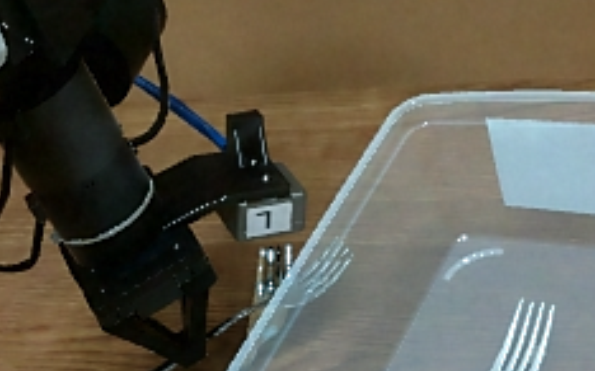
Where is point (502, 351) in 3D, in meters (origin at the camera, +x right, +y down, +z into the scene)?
(0.110, 0.089, 0.606)

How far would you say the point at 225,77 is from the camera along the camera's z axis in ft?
2.984

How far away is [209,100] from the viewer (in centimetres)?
92.8

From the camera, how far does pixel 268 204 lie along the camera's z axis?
60.0 centimetres

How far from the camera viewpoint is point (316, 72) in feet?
2.847

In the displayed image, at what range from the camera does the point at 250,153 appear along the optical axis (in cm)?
63.0

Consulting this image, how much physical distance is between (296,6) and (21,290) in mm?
289

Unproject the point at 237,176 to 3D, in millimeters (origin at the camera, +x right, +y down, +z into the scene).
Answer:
(-32, -5, 608)

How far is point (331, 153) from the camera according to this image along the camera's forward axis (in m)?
0.811

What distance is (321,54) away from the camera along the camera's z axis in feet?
2.800

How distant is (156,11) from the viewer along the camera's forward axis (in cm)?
60.7

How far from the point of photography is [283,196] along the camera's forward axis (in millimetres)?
603

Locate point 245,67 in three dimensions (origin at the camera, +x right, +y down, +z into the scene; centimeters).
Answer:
(-4.1, -9.2, 89.3)
